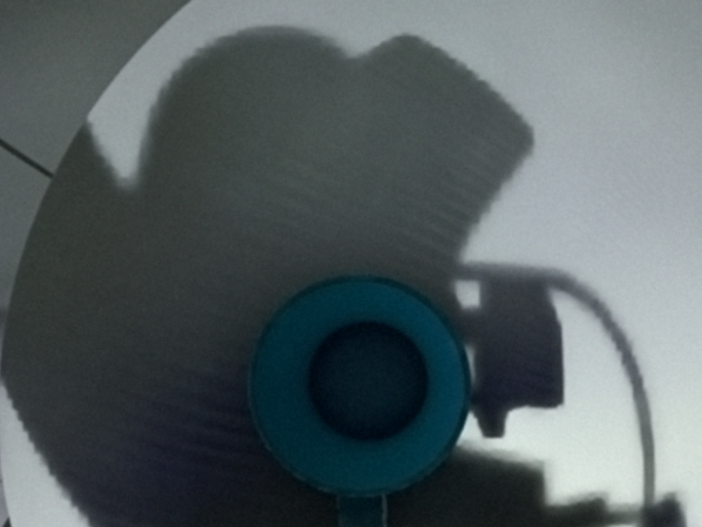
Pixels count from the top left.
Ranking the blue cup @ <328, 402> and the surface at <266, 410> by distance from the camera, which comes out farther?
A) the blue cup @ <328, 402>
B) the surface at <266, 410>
A) the blue cup @ <328, 402>
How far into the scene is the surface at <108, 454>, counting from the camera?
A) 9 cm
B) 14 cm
B) 14 cm
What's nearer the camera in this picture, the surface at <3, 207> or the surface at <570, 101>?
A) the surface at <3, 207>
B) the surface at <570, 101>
B) the surface at <570, 101>
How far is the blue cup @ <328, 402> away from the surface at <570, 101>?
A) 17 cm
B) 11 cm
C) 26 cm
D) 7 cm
A) 17 cm
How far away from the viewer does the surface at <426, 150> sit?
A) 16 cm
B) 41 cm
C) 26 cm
A) 16 cm
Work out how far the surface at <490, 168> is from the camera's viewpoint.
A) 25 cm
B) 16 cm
B) 16 cm
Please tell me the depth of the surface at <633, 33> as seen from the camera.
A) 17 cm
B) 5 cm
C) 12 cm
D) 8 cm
A) 17 cm
